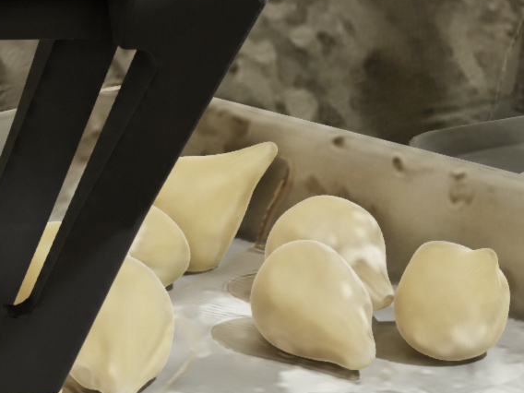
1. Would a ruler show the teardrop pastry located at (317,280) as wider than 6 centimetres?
nope
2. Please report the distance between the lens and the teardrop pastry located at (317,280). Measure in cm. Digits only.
68.7
